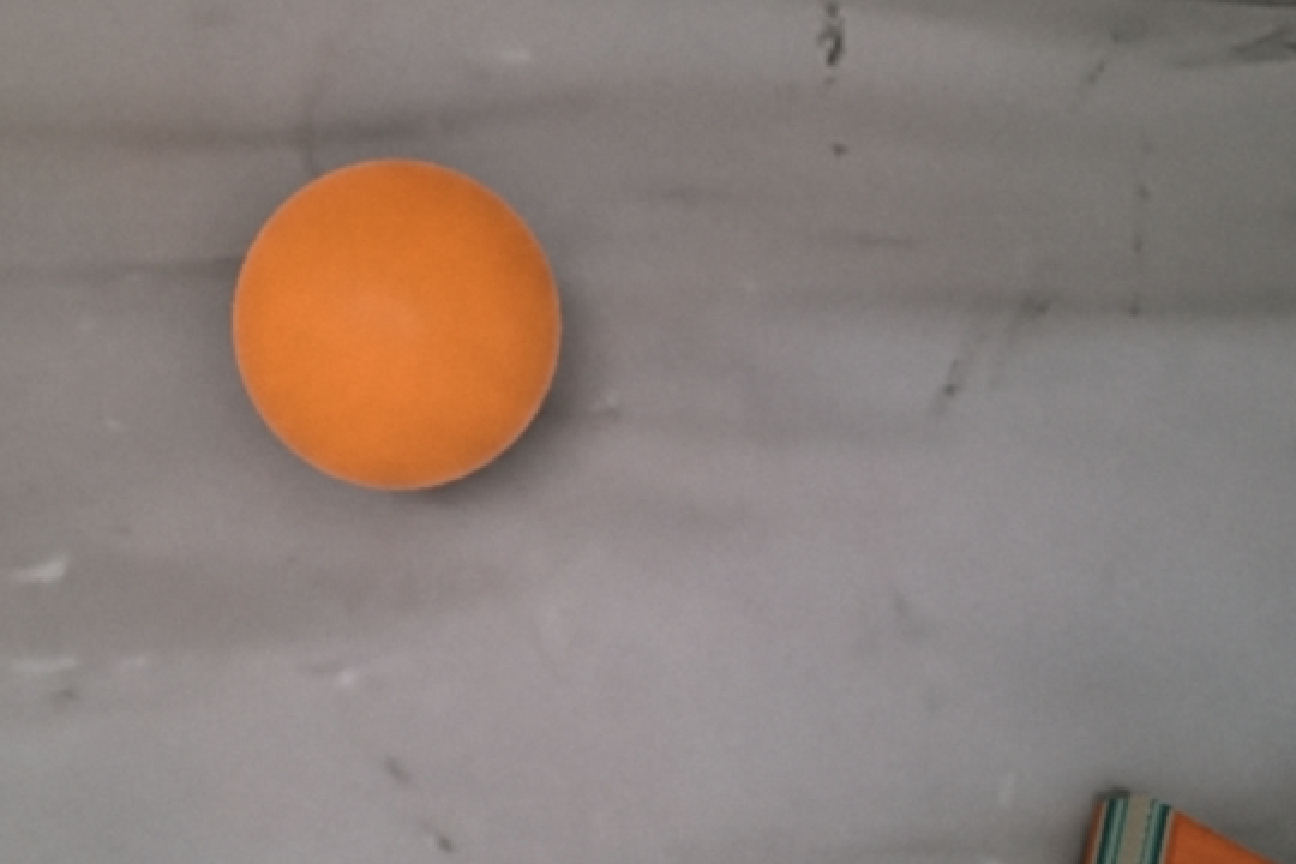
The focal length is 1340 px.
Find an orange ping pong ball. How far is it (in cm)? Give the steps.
Location: (402, 320)
Endpoints: (233, 325), (561, 325)
Size in pixels = 561 − 233 = 328 px
True size ≈ 3.8 cm
Depth = focal length × true size / size in pixels = 1340 × 3.8 / 328 = 15.5 cm
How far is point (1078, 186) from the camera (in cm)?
22.1
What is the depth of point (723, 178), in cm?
20.4
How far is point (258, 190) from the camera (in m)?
0.184
